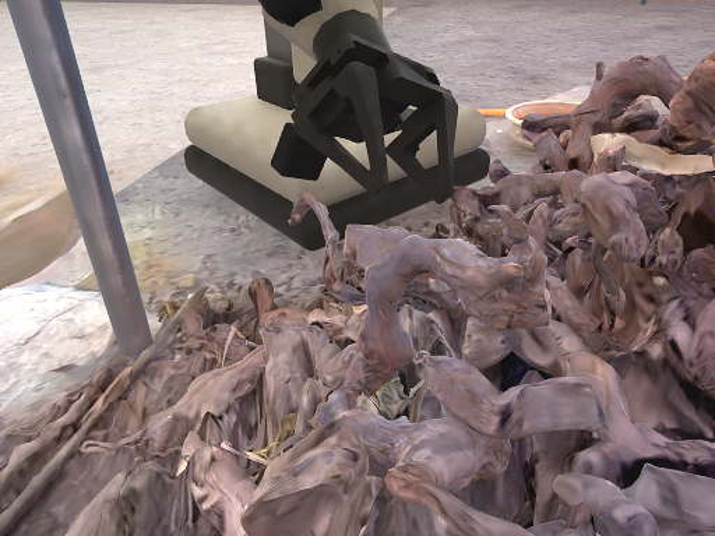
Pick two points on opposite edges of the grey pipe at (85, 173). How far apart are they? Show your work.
Actual size ≈ 4.4 cm
Opposite edges: (64, 180), (105, 167)
Size in the image = √((105 - 64)² + (180 - 167)²) = 43 px
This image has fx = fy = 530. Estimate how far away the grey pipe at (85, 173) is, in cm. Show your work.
Depth = focal length × actual size / size in the image = 530 × 4.4 / 43 = 54.2 cm
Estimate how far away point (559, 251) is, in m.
0.728
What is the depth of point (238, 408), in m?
0.591
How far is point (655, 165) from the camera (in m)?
0.563
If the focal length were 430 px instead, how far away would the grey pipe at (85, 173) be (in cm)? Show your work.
Depth = focal length × actual size / size in the image = 430 × 4.4 / 43 = 44.0 cm
